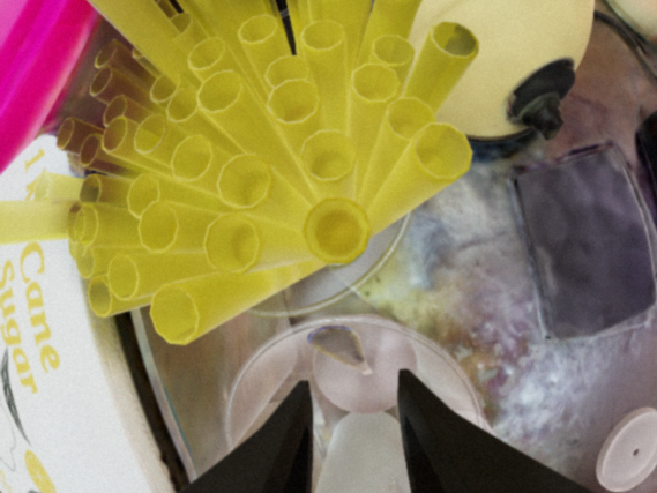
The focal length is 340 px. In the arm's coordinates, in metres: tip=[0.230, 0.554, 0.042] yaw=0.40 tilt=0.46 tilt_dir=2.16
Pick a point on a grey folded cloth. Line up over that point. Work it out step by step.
Grey folded cloth: pixel (596, 276)
Where the gripper would land: (362, 354)
Error right in the image ≈ 0.193 m
Error up in the image ≈ 0.029 m
Image right, in the arm's axes = (cos(yaw), sin(yaw)) = (cos(0.40), sin(0.40)) = (0.921, 0.389)
Image up, in the arm's axes = (-sin(yaw), cos(yaw)) = (-0.389, 0.921)
Move = error right × image right + error up × image up = 0.193 × (0.921, 0.389) + 0.029 × (-0.389, 0.921) = (0.166, 0.102) m
Goal = tip + move = (0.230, 0.554) + (0.166, 0.102) = (0.396, 0.656) m
Length of the move = √(0.166² + 0.102²) = 0.195 m
Lined up to begin with (within 0.02 m)? 0.195 ≥ 0.02, so no
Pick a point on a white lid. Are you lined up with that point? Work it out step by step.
White lid: pixel (632, 471)
Where the gripper would land: (362, 354)
Error right in the image ≈ 0.273 m
Error up in the image ≈ -0.182 m
Image right, in the arm's axes = (cos(yaw), sin(yaw)) = (cos(0.40), sin(0.40)) = (0.921, 0.389)
Image up, in the arm's axes = (-sin(yaw), cos(yaw)) = (-0.389, 0.921)
Move = error right × image right + error up × image up = 0.273 × (0.921, 0.389) + (-0.182) × (-0.389, 0.921) = (0.322, -0.061) m
Goal = tip + move = (0.230, 0.554) + (0.322, -0.061) = (0.552, 0.493) m
Length of the move = √(0.322² + (-0.061)²) = 0.328 m
Lined up (within 0.02 m)? 0.328 ≥ 0.02, so no
